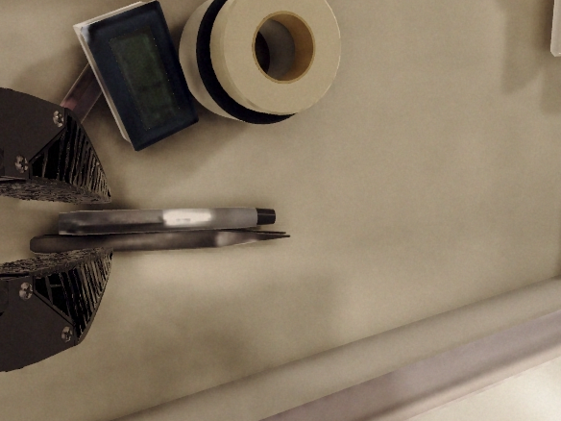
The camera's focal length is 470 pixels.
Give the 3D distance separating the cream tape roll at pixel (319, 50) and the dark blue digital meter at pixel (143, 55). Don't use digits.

Sixty-six millimetres.

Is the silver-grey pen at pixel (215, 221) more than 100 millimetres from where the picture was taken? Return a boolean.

True

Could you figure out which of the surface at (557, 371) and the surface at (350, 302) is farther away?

The surface at (350, 302).

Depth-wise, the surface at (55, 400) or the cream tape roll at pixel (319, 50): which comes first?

The cream tape roll at pixel (319, 50).

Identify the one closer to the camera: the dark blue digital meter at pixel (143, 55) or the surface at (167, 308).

The dark blue digital meter at pixel (143, 55).

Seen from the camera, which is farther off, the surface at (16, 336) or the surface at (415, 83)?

The surface at (415, 83).

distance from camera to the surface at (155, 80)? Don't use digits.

One hundred eighty-two millimetres.

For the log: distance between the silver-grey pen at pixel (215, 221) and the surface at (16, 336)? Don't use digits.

One hundred eleven millimetres.

